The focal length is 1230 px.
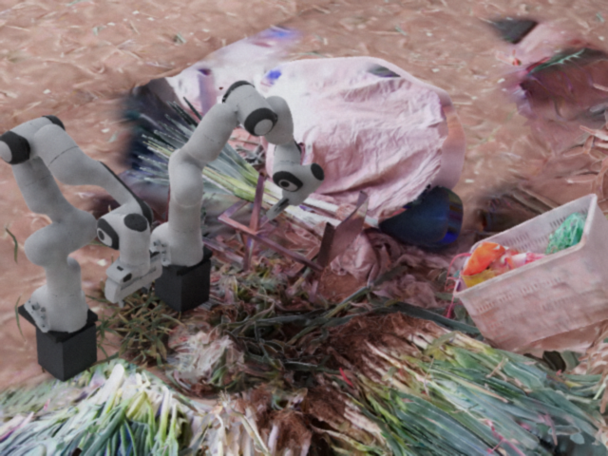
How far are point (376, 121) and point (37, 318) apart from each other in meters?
1.575

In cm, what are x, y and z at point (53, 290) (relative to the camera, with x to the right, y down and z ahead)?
(-79.2, 19.7, 389.0)

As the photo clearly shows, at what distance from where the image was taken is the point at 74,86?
5724 millimetres

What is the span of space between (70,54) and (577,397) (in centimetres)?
317.2

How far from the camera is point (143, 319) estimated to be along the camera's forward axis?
434.6 centimetres

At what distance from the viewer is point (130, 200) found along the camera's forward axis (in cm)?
363.4

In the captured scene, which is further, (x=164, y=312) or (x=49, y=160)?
(x=164, y=312)

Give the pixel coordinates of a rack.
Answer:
(351, 223)

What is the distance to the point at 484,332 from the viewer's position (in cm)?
430.4

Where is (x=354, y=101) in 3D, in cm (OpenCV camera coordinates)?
(20.1, -50.2, 486.5)

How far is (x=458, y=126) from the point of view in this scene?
4.914m

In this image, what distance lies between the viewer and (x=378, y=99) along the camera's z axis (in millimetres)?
4912

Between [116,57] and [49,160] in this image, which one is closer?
[49,160]

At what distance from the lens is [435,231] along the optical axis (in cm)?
472.8

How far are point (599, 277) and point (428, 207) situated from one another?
879 mm

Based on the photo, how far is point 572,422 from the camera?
12.569ft

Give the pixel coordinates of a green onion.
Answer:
[218,179]

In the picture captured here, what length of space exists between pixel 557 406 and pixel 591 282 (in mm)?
437

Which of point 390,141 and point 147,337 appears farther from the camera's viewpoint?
point 390,141
